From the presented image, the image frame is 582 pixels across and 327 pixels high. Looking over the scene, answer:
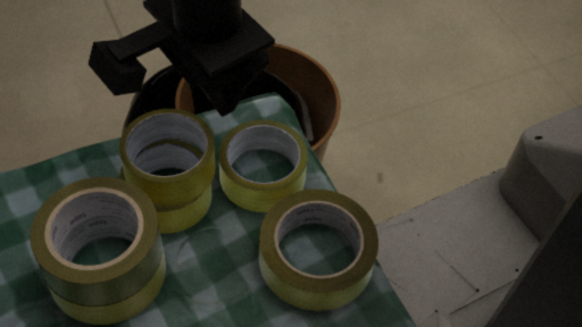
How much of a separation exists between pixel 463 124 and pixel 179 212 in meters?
0.855

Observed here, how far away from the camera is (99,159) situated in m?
0.775

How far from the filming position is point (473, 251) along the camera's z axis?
964 mm

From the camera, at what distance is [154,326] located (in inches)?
26.13

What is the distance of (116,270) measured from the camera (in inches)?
23.77

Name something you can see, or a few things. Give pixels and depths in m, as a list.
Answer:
- thick tape roll (339, 292): 0.655 m

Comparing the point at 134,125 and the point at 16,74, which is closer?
the point at 134,125

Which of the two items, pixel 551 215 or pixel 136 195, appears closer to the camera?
pixel 136 195

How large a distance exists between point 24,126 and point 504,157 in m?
0.915

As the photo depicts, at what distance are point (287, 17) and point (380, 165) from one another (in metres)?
0.434

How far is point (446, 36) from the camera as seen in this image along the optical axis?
156.0 cm

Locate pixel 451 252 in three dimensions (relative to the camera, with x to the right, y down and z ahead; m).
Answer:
(0.216, 0.120, 0.960)

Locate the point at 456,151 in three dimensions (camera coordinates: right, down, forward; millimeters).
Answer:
(317, -23, 1371)

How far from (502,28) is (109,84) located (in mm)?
1215

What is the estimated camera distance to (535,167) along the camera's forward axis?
92.6cm

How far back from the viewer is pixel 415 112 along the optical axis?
1424mm

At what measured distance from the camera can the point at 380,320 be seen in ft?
2.227

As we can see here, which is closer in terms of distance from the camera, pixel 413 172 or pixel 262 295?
pixel 262 295
